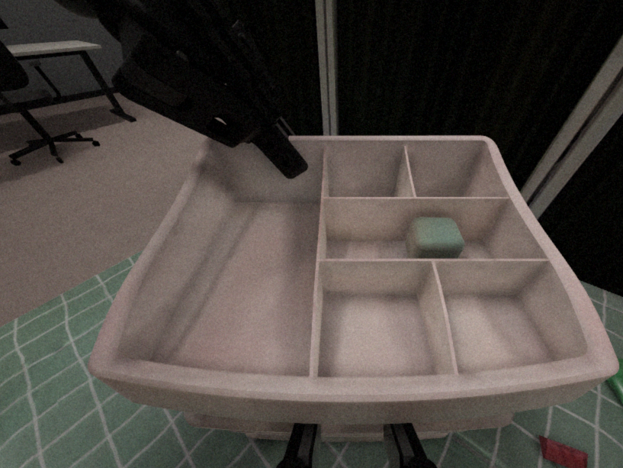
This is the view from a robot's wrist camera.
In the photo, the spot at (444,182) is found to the right of the gripper.
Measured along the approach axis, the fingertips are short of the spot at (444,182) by 4 cm.
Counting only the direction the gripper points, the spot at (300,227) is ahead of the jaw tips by 4 cm.
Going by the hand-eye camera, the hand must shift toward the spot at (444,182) up.
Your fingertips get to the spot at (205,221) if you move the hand 10 cm to the left, 12 cm up and 2 cm forward.
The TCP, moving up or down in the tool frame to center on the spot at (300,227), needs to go 12 cm up.
